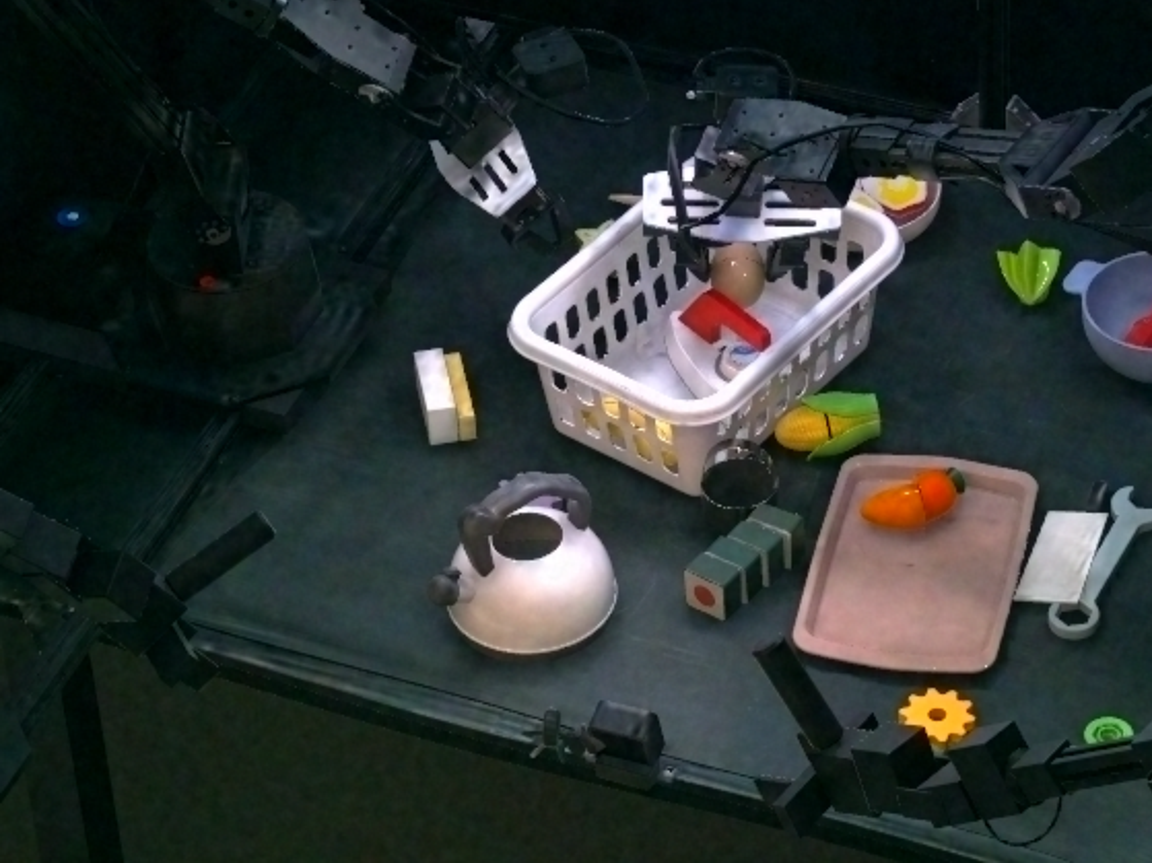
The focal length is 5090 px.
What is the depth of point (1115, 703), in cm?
363.2
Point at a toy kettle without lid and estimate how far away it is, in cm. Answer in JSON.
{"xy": [514, 614], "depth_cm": 366.5}
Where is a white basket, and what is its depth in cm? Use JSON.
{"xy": [806, 326], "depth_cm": 378.6}
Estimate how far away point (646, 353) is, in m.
3.940
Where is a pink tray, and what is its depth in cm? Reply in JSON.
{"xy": [922, 608], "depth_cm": 371.1}
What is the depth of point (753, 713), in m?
3.641
